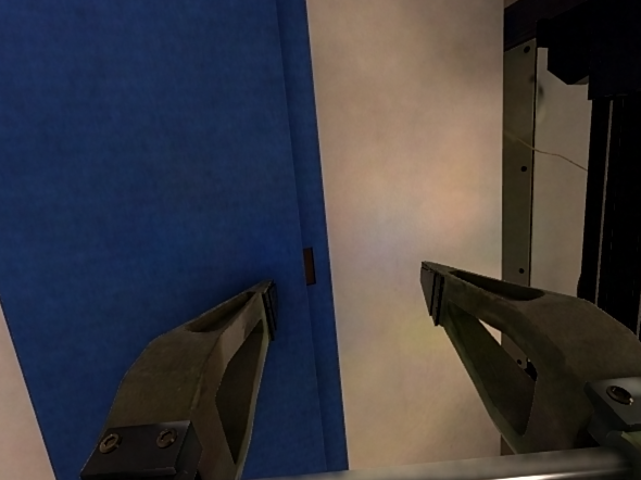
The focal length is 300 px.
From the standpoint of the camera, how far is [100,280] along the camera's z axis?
115 mm

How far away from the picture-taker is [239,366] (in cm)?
11.3

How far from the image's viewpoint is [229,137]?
0.408ft

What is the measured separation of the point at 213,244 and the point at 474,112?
23.6 centimetres

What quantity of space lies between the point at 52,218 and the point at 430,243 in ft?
0.777

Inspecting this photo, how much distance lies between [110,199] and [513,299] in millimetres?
146

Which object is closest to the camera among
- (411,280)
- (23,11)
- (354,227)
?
(23,11)

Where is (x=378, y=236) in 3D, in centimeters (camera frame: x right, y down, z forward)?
(4.5, -0.3, 23.2)

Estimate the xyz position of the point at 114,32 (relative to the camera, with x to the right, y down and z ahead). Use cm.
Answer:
(-7.2, -7.3, 10.6)

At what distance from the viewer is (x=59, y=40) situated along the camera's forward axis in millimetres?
101

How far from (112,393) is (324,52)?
218mm

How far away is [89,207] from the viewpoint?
11.0 centimetres

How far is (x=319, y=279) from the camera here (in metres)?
0.151

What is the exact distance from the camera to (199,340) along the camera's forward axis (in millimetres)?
80

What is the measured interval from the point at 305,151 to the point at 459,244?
184 mm

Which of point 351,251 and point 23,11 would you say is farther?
point 351,251

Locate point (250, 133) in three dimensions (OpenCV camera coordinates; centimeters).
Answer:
(-2.9, -4.5, 12.7)

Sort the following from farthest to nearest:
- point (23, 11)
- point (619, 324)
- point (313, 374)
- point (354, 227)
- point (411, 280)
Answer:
1. point (411, 280)
2. point (354, 227)
3. point (313, 374)
4. point (23, 11)
5. point (619, 324)

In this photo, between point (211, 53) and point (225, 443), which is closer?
point (225, 443)

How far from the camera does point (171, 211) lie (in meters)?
0.120

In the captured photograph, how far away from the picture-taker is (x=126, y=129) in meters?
0.111

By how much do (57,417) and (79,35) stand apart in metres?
0.140

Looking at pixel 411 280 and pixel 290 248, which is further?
pixel 411 280
